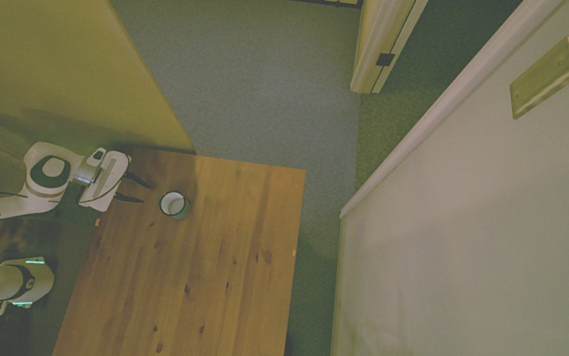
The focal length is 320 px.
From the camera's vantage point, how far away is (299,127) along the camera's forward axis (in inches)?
83.26

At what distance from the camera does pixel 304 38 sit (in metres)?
2.346

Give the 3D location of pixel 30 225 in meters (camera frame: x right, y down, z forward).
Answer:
(-1.041, 0.193, 1.294)

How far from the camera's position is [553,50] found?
43.2 cm

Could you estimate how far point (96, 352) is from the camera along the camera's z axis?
40.11 inches

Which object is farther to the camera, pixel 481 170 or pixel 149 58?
pixel 149 58

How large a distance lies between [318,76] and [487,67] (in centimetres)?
175.7

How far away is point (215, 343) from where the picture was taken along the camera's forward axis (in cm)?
103.4

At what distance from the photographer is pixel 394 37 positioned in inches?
67.15

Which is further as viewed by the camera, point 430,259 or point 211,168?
point 211,168

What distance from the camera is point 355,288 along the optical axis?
1.360 meters

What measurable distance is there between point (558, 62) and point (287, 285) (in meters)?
0.926

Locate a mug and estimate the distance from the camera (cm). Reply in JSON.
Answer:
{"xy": [175, 207], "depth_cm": 117.1}

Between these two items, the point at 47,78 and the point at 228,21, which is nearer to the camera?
the point at 47,78

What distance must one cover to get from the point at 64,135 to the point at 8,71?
428 mm

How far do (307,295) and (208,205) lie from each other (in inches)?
36.27

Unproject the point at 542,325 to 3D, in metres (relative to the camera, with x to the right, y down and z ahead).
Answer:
(0.325, 0.185, 0.397)

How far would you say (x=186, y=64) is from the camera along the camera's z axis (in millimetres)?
2255
